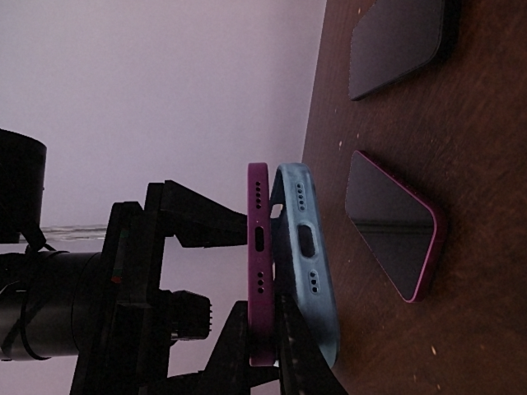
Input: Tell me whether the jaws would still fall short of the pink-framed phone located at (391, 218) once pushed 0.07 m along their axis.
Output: yes
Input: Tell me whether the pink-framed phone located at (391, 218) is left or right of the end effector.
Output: right
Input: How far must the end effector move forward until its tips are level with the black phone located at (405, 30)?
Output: 0.157 m
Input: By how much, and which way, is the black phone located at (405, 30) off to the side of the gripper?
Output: 0.099 m right
